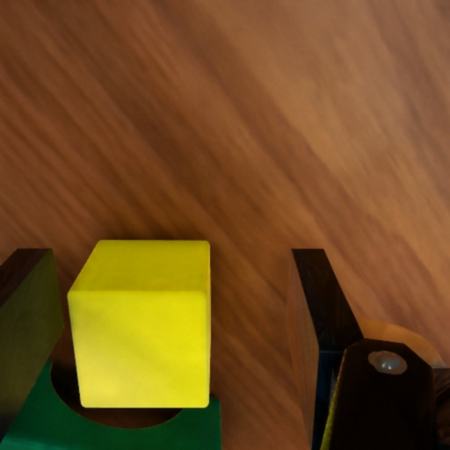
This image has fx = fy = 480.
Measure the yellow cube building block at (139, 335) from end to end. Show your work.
True size ≈ 3.9 cm
Edges: (139, 240), (139, 407)
Apparent size = 407 - 240 = 167 px
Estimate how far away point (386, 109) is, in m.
0.11
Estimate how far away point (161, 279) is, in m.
0.10
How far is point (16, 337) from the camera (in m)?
0.09
